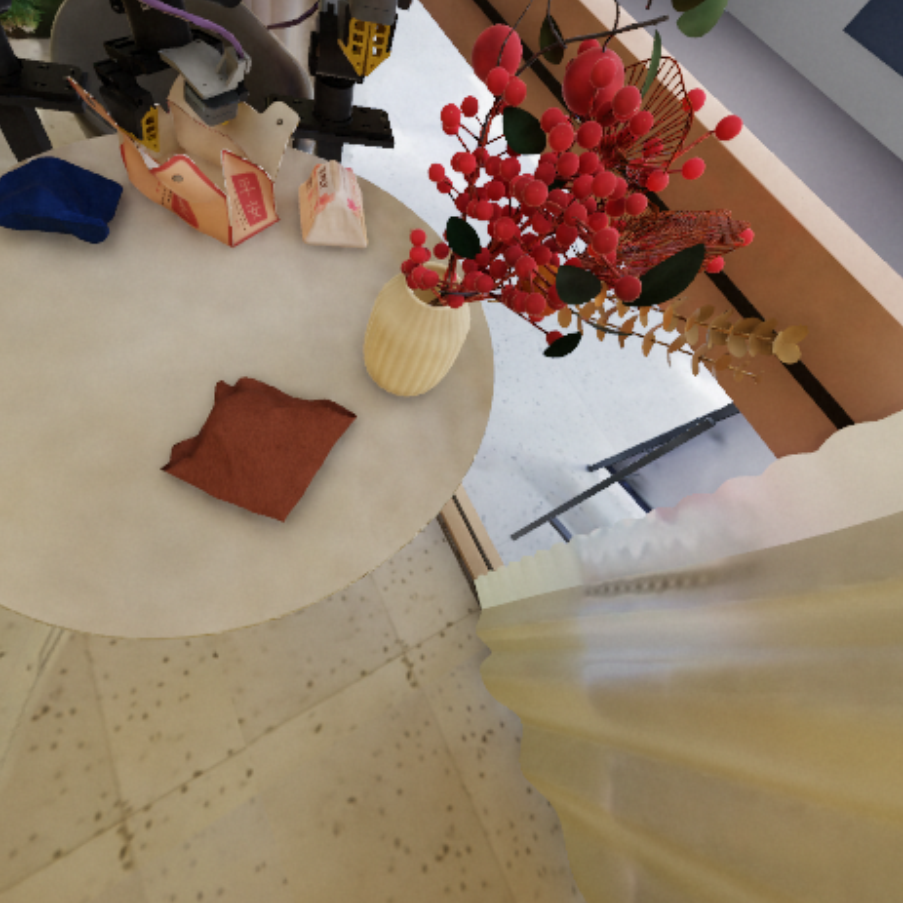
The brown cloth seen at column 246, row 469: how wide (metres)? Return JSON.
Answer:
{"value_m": 0.121}
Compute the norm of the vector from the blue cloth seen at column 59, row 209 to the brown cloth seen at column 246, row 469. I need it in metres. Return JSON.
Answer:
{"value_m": 0.371}
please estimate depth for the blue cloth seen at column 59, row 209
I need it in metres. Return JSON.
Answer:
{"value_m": 0.520}
